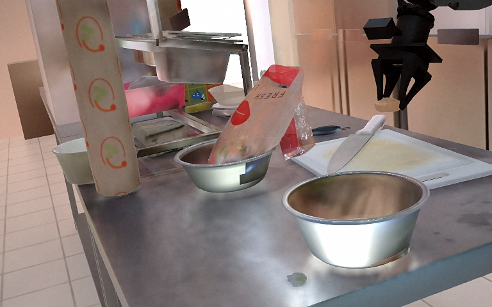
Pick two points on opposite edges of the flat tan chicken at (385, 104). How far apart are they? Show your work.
Actual span ≈ 4.0 cm
Edges: (374, 105), (399, 104)
Span in the image = sqrt((399 - 374)^2 + (105 - 104)^2) = 25 px
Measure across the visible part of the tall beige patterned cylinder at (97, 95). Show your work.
Actual span ≈ 8.6 cm
Edges: (76, 100), (124, 90)
Span in the image = sqrt((124 - 76)^2 + (100 - 90)^2) = 49 px
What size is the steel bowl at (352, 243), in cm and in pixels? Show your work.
Actual span ≈ 13.9 cm
Edges: (294, 219), (417, 219)
Span in the image = 417 - 294 = 123 px
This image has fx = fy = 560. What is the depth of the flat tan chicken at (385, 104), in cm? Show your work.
Distance = focal length * actual span / span in the image = 560 * 4.0 / 25 = 89.6 cm
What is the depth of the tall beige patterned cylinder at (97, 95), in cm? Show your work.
Distance = focal length * actual span / span in the image = 560 * 8.6 / 49 = 98.3 cm
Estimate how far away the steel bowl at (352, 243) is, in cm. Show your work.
Distance = focal length * actual span / span in the image = 560 * 13.9 / 123 = 63.3 cm
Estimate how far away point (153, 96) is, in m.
1.459
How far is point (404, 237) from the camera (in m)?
0.634
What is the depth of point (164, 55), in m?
1.139
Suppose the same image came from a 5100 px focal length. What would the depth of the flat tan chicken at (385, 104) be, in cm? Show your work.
Distance = focal length * actual span / span in the image = 5100 * 4.0 / 25 = 816.0 cm
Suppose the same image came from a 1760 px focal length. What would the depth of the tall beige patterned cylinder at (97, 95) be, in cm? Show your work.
Distance = focal length * actual span / span in the image = 1760 * 8.6 / 49 = 308.9 cm
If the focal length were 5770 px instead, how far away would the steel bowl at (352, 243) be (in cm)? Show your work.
Distance = focal length * actual span / span in the image = 5770 * 13.9 / 123 = 652.1 cm
